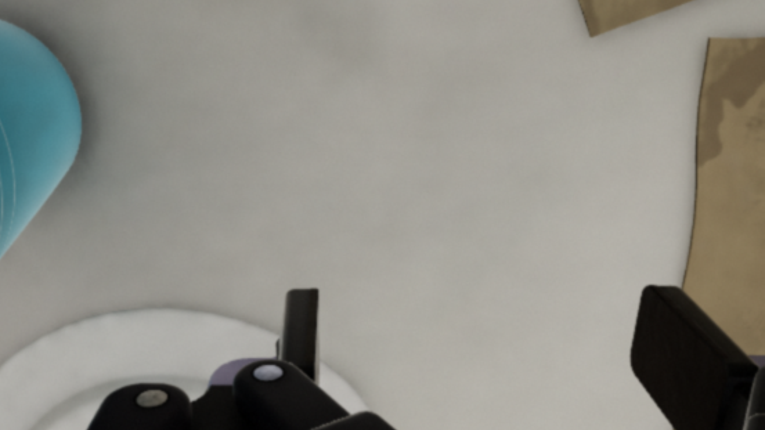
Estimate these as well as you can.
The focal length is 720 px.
**Question:** Is the point at (667, 155) at a distance of less than 0.06 m from the tips of the gripper fingers? Yes or no?
**Answer:** no

**Question:** Is the point at (386, 213) on the gripper's line, within 0.03 m? Yes or no?
**Answer:** yes

**Question:** Sighting down the gripper, is the point at (480, 362) within 0.03 m of that line? Yes or no?
**Answer:** no

